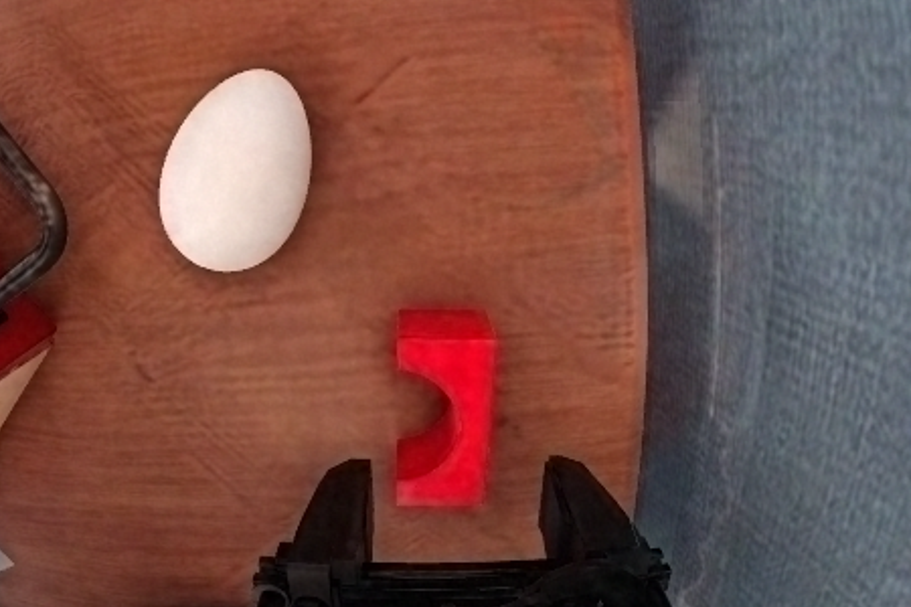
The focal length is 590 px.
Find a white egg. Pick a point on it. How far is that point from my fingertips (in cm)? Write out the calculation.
Where the fingertips would meet: at (456, 488), depth ≈ 16.7 cm
White egg: at (221, 146), depth ≈ 14.1 cm
Forward = object depth − fingertip depth = 14.1 − 16.7 = -2.6 cm
Right of the fingertips ≈ -6.1 cm
Down from the fingertips ≈ -9.6 cm
Straight-line distance = √(forward² + right² + down²) = √((-2.6)² + (-6.1)² + (-9.6)²) = 11.7 cm
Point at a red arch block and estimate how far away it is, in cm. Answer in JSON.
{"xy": [426, 472], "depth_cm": 18.0}
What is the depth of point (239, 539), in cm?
21.8
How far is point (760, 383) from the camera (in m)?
0.222
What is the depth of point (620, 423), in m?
0.207
